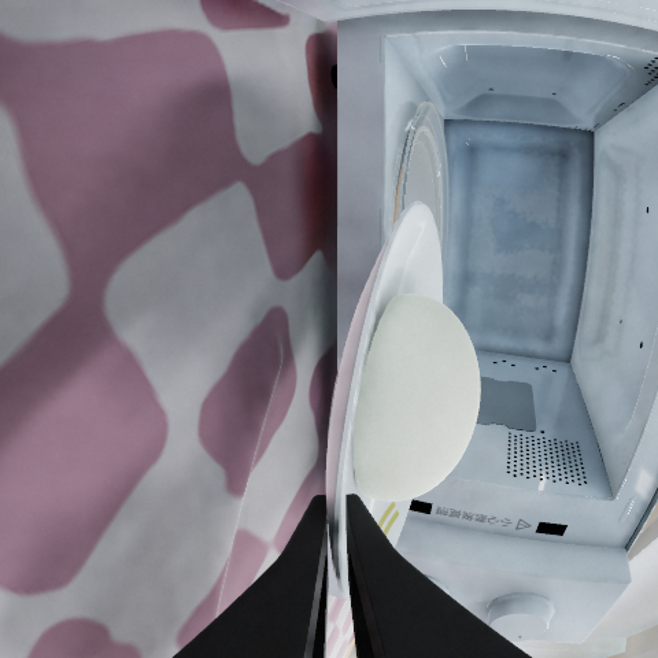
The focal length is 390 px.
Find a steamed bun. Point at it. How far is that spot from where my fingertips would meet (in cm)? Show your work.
Where the fingertips would meet: pixel (336, 510), depth ≈ 10.2 cm
Steamed bun: pixel (417, 335), depth ≈ 12.8 cm
Ahead = object depth − fingertip depth = 12.8 − 10.2 = 2.6 cm
Right of the fingertips ≈ 2.7 cm
Down from the fingertips ≈ -4.8 cm
Distance = √(ahead² + right² + down²) = √(2.6² + 2.7² + (-4.8)²) = 6.1 cm
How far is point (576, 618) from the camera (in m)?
0.203
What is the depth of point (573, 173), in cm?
36.5
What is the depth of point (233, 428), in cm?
17.6
